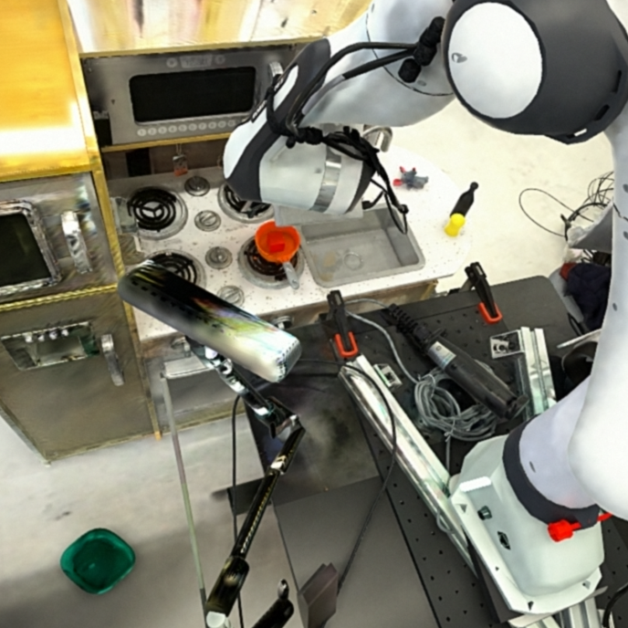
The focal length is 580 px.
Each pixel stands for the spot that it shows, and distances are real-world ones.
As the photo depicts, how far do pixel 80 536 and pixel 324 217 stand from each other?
3.248ft

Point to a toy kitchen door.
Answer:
(74,399)

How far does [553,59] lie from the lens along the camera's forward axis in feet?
1.06

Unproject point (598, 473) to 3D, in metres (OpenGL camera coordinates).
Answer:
(0.218, -0.122, -0.444)

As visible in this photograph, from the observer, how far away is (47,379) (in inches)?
42.39

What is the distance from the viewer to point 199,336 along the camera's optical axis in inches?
19.95

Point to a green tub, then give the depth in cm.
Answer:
[97, 559], 136.3 cm

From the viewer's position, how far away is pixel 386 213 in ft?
4.30

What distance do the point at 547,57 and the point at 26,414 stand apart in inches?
45.87

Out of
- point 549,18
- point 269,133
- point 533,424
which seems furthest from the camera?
point 533,424

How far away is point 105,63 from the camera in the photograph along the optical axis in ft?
2.68

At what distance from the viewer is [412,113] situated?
52.6cm

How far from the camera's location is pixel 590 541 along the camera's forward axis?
67.9 cm

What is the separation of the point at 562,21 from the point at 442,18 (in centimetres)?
12.7

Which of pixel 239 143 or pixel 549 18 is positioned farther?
pixel 239 143

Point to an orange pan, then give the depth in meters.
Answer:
[261, 236], 1.177 meters

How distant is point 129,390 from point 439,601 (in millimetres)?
757

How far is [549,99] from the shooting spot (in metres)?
0.34

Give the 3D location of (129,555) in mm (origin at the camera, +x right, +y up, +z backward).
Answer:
(-439, -573, -1378)

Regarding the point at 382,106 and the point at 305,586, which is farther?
the point at 305,586
